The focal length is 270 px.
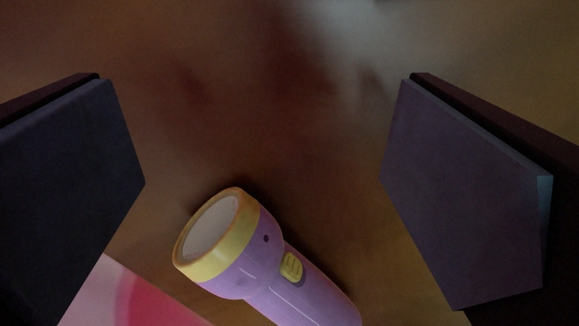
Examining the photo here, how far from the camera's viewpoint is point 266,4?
10.0cm

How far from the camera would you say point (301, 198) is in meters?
0.145

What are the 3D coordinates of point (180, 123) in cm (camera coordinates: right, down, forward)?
(-5.0, -1.8, 12.6)

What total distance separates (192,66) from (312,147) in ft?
0.205

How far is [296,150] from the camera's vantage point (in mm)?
130

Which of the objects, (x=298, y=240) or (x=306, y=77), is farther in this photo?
(x=298, y=240)

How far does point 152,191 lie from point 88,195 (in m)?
0.103

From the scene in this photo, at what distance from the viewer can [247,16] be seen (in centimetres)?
10.2

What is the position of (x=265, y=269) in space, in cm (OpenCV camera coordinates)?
(-1.0, 4.5, 11.7)

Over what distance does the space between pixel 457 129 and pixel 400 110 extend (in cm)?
2.1

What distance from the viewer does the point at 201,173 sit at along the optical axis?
0.140m

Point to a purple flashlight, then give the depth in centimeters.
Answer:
(290, 288), 13.1 centimeters

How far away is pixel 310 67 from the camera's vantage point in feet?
0.362

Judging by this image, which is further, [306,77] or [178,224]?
[178,224]

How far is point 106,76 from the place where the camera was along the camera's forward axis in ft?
0.381

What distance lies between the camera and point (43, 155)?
0.135 ft

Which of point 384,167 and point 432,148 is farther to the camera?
point 384,167

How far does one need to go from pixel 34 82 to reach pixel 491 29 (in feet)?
0.612
